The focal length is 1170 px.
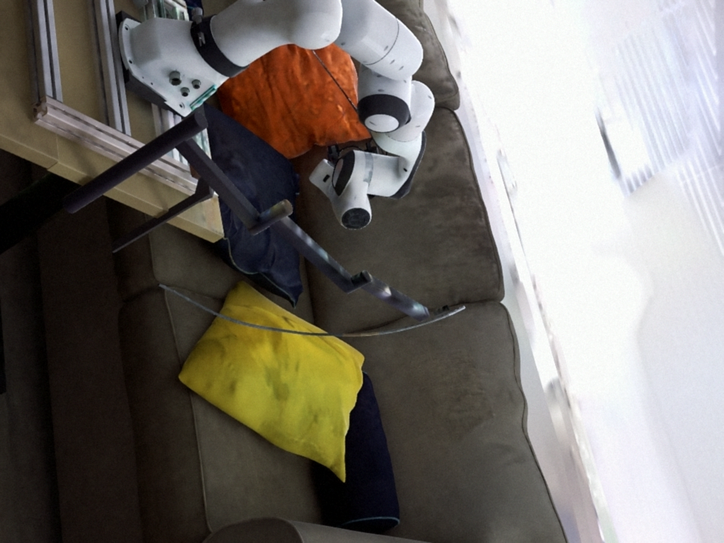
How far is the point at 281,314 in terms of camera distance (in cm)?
266.6

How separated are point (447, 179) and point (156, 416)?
41.06 inches

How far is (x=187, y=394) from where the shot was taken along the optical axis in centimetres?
241.3

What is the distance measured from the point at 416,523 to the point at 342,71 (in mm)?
1197

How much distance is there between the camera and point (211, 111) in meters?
2.751

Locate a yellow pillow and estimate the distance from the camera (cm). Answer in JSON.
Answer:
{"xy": [266, 391], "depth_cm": 245.9}

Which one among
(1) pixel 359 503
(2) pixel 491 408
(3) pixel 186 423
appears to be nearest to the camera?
(3) pixel 186 423

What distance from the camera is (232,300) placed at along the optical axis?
2.659 meters

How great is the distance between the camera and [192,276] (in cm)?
264.8

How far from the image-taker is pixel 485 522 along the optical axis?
102.14 inches

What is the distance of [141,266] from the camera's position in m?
2.576

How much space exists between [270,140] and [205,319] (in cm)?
60.9

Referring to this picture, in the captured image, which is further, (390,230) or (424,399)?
(390,230)

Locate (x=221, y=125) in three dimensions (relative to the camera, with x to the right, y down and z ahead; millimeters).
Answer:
(-325, -338, 2701)

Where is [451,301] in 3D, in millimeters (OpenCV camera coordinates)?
(224, 75, 2925)

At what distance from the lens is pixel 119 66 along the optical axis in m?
2.159

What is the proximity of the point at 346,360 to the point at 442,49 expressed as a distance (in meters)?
1.044

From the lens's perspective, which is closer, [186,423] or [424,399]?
[186,423]
